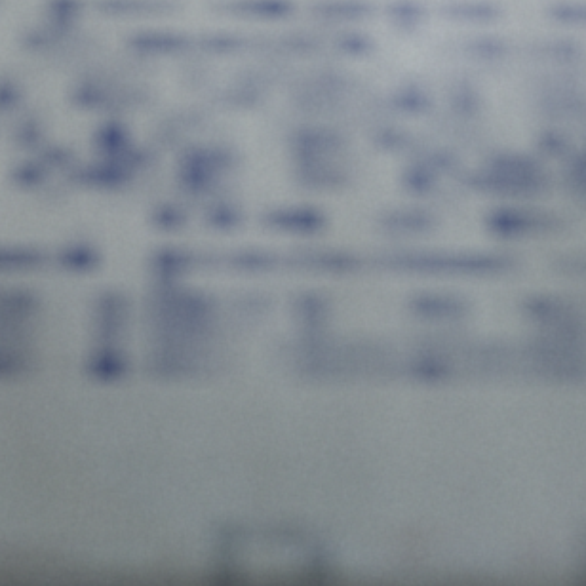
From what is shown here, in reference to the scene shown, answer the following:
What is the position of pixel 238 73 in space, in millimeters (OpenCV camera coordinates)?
(-3, -14, 73)

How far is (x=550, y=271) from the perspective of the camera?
7.2 centimetres

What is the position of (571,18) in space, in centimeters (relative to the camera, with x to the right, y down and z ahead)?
(1.8, -1.7, 7.7)

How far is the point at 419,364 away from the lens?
0.069 meters

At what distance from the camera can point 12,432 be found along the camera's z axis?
0.065 meters

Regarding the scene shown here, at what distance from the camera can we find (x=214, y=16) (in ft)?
0.243

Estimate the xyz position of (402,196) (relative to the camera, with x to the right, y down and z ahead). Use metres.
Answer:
(0.006, -0.006, 0.072)

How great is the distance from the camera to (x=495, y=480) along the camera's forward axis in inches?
2.68

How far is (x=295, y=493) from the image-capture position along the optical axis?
0.066m

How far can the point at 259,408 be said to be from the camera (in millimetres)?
67

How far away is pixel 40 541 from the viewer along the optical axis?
6.4cm

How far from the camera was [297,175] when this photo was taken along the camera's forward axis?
0.072 metres
